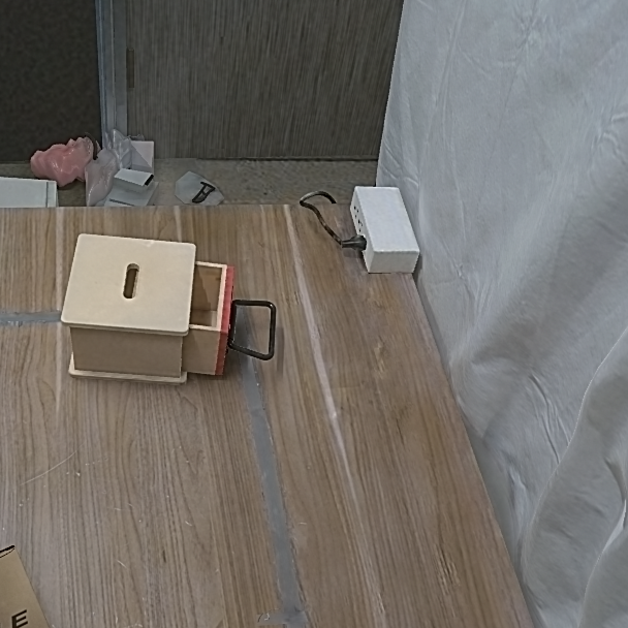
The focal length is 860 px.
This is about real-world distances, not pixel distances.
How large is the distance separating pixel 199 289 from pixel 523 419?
0.45 metres

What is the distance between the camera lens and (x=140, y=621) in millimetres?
886

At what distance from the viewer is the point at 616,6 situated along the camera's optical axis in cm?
80.8

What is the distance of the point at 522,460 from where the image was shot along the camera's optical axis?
1.05 metres

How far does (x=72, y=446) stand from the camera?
1015mm

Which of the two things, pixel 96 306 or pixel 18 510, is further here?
pixel 96 306

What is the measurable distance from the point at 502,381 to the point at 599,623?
0.31 metres

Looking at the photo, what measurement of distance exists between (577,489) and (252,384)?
43.6 centimetres

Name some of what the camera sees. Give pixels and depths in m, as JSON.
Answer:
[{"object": "white power socket box", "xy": [376, 241], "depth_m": 1.264}, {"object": "greyish plastic bag", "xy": [88, 201], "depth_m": 2.466}, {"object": "light wooden drawer box", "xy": [162, 299], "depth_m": 1.044}]

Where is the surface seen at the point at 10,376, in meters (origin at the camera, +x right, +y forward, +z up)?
(-0.384, 1.068, -0.079)

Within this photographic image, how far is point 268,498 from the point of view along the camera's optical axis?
39.71 inches

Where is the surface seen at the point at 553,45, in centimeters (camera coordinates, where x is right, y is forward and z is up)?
(24.1, 90.8, 26.9)

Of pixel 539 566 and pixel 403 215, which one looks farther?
pixel 403 215

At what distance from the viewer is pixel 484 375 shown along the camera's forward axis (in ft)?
3.49

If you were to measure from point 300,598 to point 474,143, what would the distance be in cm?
58.4

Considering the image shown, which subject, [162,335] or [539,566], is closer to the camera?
[539,566]

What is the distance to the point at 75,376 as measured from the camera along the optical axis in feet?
3.54

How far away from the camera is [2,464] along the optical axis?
985 millimetres
